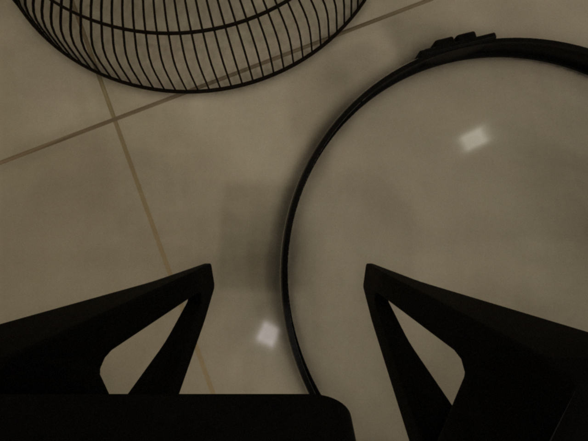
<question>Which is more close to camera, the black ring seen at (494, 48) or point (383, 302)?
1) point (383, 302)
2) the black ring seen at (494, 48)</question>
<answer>1</answer>
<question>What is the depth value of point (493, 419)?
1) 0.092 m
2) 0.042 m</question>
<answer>2</answer>
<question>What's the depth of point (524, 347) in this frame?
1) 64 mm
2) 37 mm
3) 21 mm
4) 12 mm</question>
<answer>2</answer>
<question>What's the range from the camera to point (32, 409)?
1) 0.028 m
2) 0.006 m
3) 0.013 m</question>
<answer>1</answer>
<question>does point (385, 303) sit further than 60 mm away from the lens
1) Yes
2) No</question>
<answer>1</answer>
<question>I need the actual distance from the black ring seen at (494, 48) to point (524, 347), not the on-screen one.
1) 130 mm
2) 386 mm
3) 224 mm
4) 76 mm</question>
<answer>3</answer>
